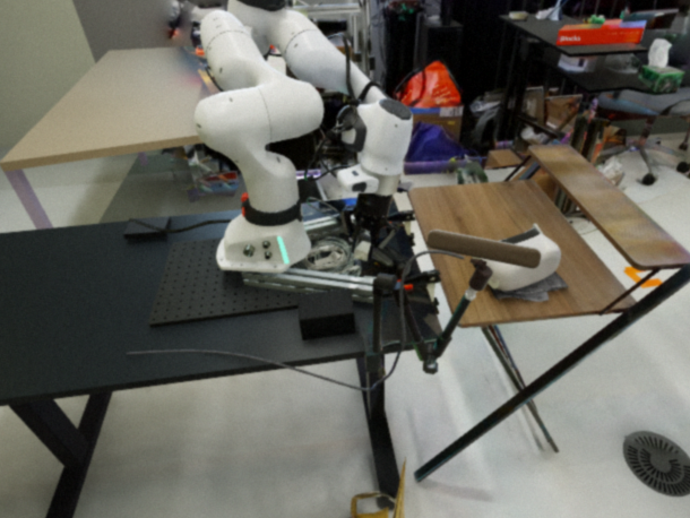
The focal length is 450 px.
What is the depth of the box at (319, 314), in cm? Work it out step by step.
True size ≈ 11.4 cm
Edges: (298, 317), (353, 310)
Apparent size = √((353 - 298)² + (317 - 310)²) = 55 px
Distance from the camera = focal length · true size / apparent size = 450 · 11.4 / 55 = 93.3 cm
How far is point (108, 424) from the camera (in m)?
1.621
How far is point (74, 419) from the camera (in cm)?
164.2
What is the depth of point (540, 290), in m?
1.109
